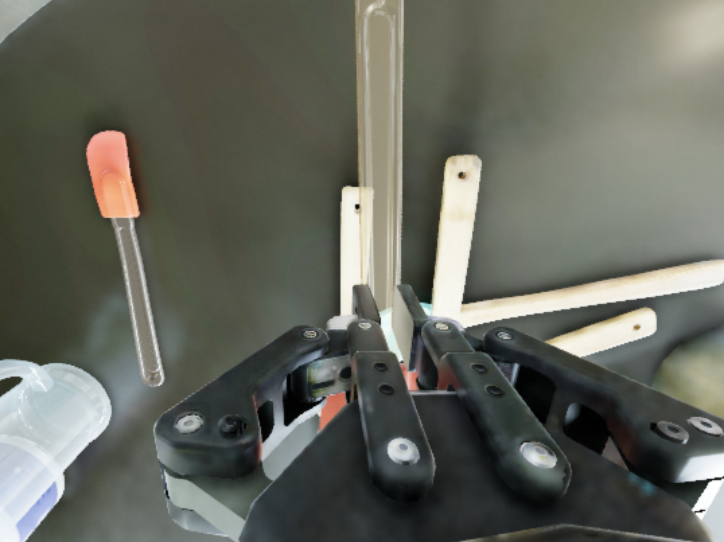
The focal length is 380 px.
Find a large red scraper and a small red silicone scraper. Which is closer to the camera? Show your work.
Large red scraper: at (384, 231), depth ≈ 16.9 cm
Small red silicone scraper: at (119, 186), depth ≈ 31.4 cm
Comparison: 16.9 < 31.4
Closer: large red scraper
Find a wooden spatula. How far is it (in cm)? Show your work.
Pixel: (450, 288)
Opposite edges: (438, 234), (470, 238)
Span in the image = √((470 - 438)² + (238 - 234)²) = 32 px
True span ≈ 2.5 cm
Depth = focal length · true span / span in the image = 380 · 2.5 / 32 = 29.7 cm
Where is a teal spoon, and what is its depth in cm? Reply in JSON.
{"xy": [623, 291], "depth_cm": 30.8}
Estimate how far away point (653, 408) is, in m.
0.090
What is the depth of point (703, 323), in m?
0.324
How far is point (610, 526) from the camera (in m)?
0.065
